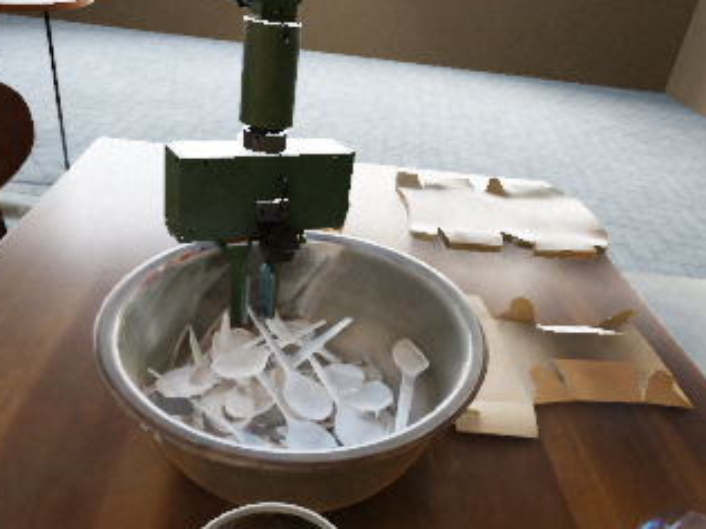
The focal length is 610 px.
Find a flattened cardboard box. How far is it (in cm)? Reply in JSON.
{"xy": [595, 356], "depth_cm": 69.7}
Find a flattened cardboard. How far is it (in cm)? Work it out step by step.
Location: (510, 213)
Edge pixels: (409, 203), (596, 220)
Size in pixels = sqrt((596 - 409)^2 + (220 - 203)^2) = 188 px
Real size ≈ 30.6 cm
Depth = focal length * real size / size in pixels = 610 * 30.6 / 188 = 99.3 cm
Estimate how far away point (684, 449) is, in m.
0.59
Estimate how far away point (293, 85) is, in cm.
47.7
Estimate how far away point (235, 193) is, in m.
0.49
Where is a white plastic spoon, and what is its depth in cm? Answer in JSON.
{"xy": [296, 382], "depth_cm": 51.6}
